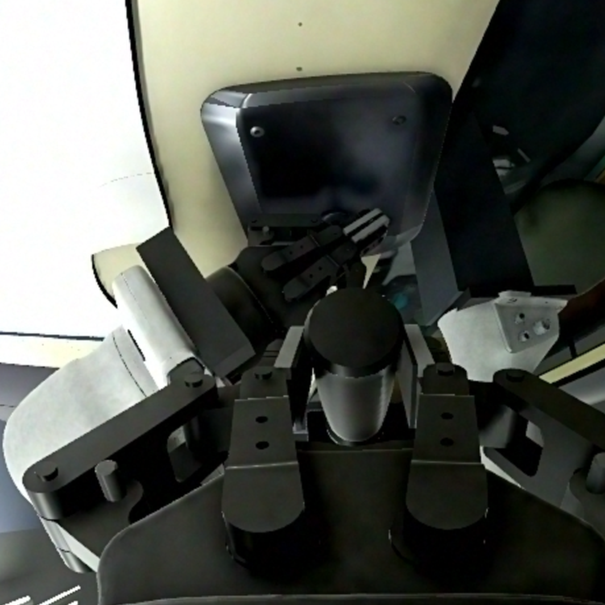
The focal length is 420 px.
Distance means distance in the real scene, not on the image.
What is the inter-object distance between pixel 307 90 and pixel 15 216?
303mm

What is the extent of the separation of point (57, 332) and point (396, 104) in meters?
0.637

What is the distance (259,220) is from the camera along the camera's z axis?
0.324 metres

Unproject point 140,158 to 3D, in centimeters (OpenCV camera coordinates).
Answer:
(-12.4, -10.5, 28.8)

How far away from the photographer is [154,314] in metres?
0.215

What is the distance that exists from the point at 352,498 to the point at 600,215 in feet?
4.963

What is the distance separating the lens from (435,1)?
0.610ft

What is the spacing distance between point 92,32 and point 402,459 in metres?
0.253

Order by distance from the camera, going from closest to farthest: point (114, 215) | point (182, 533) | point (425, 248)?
point (182, 533), point (114, 215), point (425, 248)

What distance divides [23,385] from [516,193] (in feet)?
6.582

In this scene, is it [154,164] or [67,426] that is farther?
[154,164]

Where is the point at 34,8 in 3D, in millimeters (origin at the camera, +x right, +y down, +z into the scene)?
(-156, -157, 162)

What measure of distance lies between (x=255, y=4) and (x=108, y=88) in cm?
10.7

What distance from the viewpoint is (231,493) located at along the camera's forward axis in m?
0.059

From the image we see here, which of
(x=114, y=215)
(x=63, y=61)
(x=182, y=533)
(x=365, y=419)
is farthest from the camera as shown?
(x=114, y=215)

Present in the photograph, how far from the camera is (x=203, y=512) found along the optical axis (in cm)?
6.5

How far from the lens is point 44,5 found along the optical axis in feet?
0.531

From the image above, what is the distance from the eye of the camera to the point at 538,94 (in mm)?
1128

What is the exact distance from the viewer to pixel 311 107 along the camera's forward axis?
0.810ft

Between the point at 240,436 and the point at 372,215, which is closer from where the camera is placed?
the point at 240,436

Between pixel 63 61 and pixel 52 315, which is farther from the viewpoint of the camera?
pixel 52 315

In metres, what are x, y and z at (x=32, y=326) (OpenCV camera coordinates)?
(-0.447, 0.047, 0.602)

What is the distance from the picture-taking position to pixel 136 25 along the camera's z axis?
195mm
